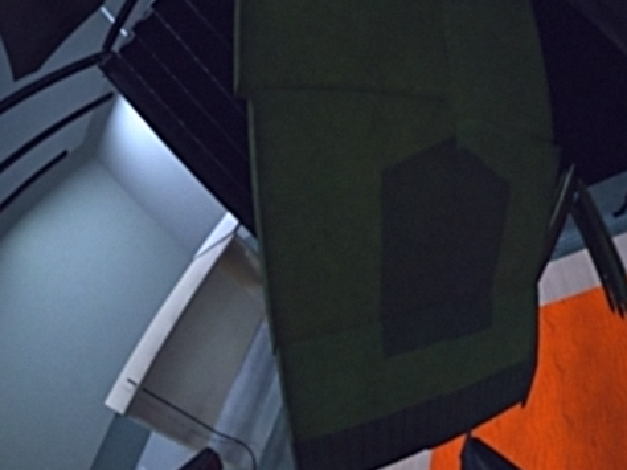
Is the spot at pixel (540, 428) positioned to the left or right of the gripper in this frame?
right
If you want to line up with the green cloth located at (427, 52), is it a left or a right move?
right
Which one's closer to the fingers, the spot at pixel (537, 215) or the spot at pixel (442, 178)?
spot at pixel (442, 178)
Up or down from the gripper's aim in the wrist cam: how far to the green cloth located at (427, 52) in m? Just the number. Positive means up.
0.132
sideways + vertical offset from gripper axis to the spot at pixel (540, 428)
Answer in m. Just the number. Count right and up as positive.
0.216, -0.160
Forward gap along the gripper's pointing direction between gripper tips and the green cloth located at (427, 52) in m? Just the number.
0.045
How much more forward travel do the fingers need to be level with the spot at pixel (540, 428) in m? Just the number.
0.126
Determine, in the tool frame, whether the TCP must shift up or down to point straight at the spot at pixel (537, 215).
up
